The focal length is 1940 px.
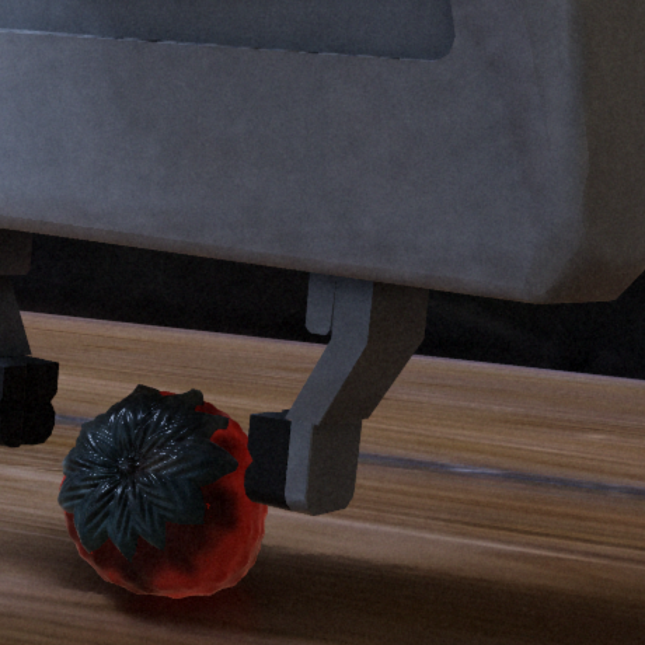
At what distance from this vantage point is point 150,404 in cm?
39.4

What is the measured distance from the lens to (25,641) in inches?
14.49

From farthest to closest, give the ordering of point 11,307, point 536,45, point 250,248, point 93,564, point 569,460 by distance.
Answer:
point 569,460 → point 11,307 → point 93,564 → point 250,248 → point 536,45

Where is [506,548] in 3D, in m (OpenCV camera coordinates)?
(0.045, 0.056, 0.476)

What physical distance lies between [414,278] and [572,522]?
0.190 m

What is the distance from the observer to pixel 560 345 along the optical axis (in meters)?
0.851

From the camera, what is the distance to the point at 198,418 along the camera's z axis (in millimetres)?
389

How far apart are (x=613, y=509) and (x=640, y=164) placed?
213mm

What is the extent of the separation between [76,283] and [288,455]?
1.849ft

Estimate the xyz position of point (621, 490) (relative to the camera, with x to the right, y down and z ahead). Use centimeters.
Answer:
(8.7, 4.9, 56.3)

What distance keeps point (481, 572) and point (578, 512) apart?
0.084 meters

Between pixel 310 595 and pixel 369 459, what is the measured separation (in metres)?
0.170

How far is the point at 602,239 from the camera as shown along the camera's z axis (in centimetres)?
32.6

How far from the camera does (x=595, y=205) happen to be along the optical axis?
323 mm

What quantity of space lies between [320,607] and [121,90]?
117mm

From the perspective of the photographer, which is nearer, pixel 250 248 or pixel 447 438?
pixel 250 248

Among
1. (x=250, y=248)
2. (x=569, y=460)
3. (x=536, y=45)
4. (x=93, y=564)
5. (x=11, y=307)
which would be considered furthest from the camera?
(x=569, y=460)

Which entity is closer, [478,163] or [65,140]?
[478,163]

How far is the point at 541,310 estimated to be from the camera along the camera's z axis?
0.854 metres

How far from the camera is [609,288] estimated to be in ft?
1.118

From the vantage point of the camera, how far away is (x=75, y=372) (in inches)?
28.69

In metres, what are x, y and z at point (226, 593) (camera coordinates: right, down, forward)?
(-0.021, 0.058, 0.414)

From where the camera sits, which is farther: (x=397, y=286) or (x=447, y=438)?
(x=447, y=438)
